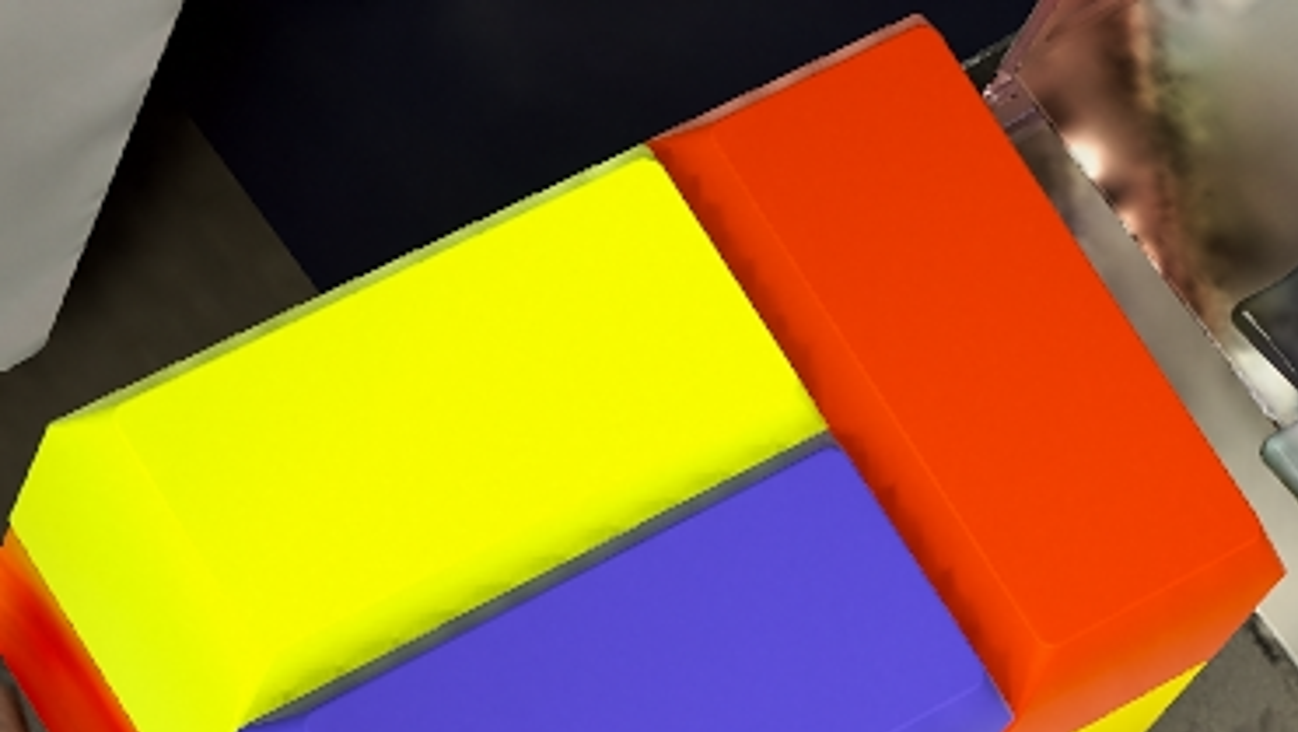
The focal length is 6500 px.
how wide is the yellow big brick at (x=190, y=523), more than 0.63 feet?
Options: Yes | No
No

